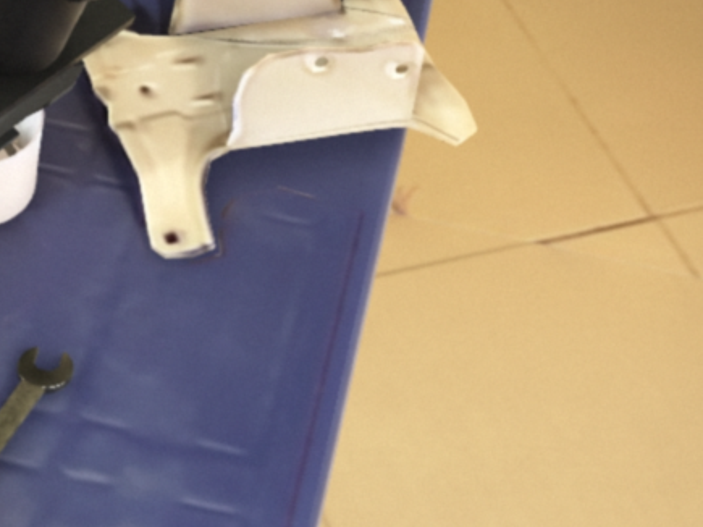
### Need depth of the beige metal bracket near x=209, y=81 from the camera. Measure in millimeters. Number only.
907

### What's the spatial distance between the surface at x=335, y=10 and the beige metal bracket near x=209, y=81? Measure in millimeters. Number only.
81

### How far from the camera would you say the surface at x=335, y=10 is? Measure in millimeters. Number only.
951

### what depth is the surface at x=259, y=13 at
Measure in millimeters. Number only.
936

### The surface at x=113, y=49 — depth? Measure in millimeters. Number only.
918

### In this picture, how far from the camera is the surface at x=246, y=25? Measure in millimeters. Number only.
939

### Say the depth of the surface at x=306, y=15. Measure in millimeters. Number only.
947

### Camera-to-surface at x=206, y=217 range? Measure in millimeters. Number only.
864

